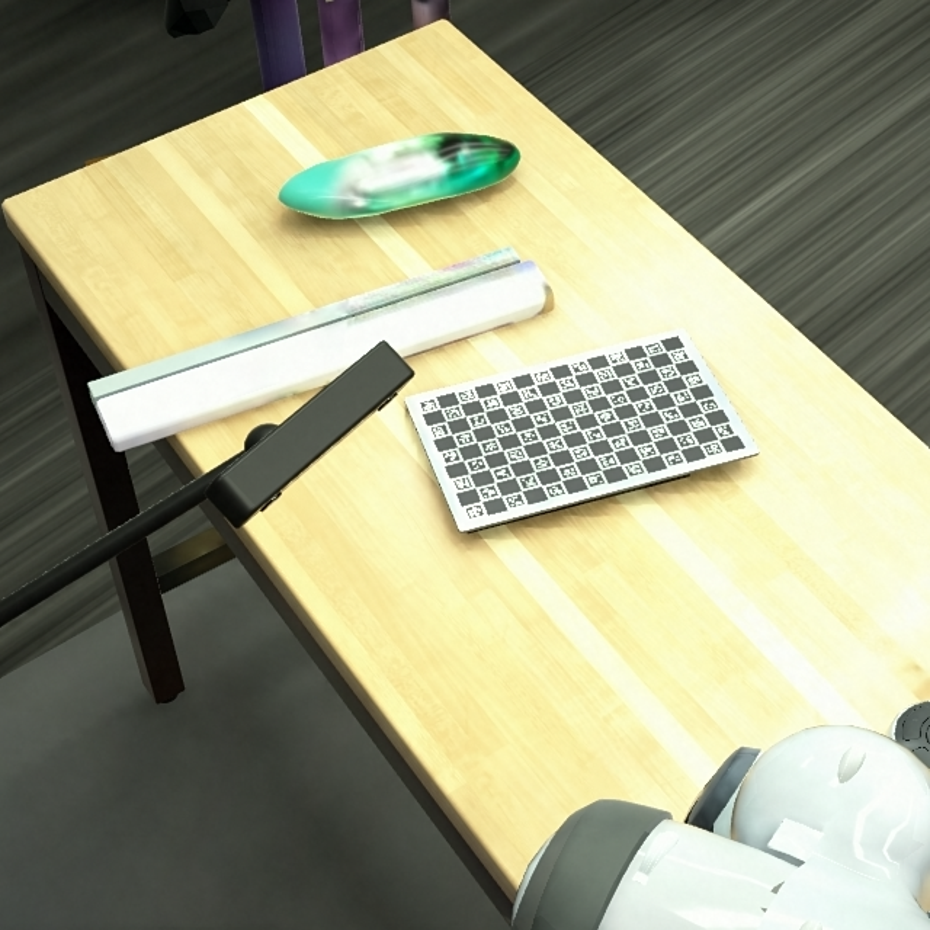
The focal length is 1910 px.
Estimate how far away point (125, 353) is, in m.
1.992
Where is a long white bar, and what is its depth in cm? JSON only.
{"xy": [153, 395], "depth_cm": 191.6}
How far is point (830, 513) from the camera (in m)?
1.809
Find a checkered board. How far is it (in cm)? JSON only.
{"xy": [542, 429], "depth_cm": 187.4}
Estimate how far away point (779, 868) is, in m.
0.815
